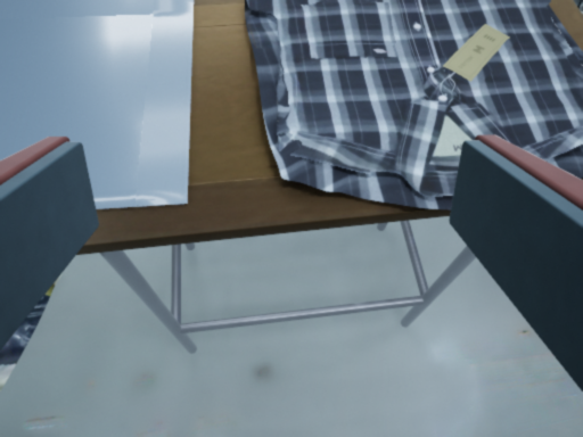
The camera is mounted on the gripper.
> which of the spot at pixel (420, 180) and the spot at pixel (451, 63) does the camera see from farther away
the spot at pixel (451, 63)
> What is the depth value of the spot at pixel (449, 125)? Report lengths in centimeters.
about 50.9 centimetres
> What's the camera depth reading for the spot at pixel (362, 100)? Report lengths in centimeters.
about 52.4 centimetres
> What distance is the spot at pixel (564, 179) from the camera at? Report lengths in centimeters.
about 6.9 centimetres
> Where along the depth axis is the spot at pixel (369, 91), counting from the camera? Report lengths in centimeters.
about 53.1 centimetres
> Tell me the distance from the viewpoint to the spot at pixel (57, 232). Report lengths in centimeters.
about 8.0 centimetres
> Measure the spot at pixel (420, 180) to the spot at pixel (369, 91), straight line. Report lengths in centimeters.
about 13.5 centimetres
